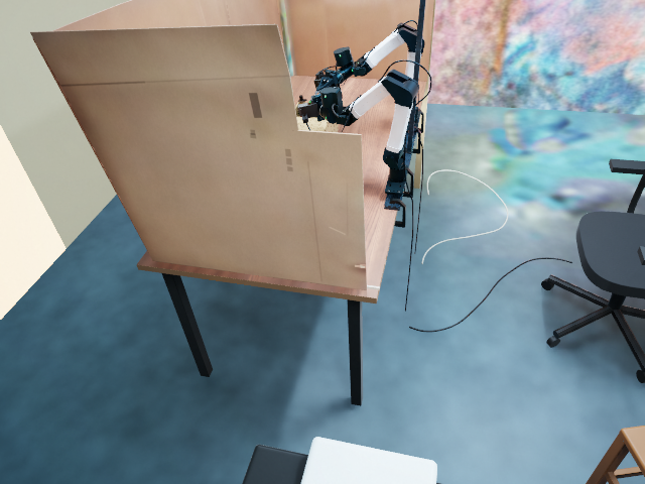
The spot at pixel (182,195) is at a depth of 1.53m.
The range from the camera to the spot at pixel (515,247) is 2.79m.
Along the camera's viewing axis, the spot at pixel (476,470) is 1.89m out.
